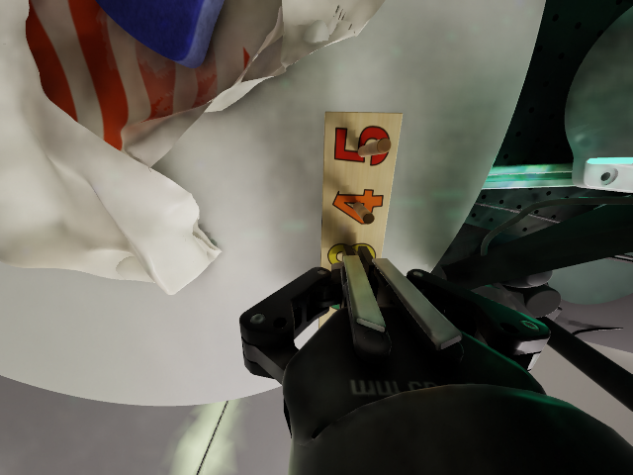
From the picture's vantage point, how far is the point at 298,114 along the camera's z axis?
182 mm

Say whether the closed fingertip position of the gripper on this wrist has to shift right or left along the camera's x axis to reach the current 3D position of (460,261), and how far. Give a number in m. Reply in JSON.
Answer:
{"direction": "right", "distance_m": 0.123}

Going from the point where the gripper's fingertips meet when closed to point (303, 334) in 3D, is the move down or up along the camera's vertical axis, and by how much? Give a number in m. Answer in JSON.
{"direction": "down", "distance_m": 0.117}

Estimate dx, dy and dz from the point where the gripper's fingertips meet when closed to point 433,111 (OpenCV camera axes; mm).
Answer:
(73, -129, 9)

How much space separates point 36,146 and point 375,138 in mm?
254

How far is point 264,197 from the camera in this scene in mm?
209

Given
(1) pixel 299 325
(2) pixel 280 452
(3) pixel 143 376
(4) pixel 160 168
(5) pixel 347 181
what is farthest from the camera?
(2) pixel 280 452

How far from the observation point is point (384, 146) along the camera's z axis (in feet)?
0.33

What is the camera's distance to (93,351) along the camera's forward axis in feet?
0.96

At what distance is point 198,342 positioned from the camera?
0.28m

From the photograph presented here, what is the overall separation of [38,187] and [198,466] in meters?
0.81

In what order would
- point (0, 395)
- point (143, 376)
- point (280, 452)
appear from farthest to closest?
point (280, 452), point (0, 395), point (143, 376)

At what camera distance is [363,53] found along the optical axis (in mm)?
166

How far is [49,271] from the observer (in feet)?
0.81

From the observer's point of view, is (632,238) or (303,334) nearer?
(632,238)

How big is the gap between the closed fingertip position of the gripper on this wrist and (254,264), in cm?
12.6

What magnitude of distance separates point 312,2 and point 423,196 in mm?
170

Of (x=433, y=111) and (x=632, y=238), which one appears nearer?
(x=632, y=238)

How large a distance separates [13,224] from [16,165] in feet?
0.20

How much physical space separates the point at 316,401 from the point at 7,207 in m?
0.29

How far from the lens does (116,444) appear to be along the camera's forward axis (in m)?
0.49

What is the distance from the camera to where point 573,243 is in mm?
133

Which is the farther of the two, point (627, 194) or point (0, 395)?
point (0, 395)

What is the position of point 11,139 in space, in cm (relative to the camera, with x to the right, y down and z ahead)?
(-22.0, -7.1, 14.3)

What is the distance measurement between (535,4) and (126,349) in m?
0.58

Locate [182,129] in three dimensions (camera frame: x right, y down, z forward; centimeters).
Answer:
(-9.3, -7.5, 13.7)

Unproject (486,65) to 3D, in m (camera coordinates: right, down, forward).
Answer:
(0.142, -0.144, 0.166)
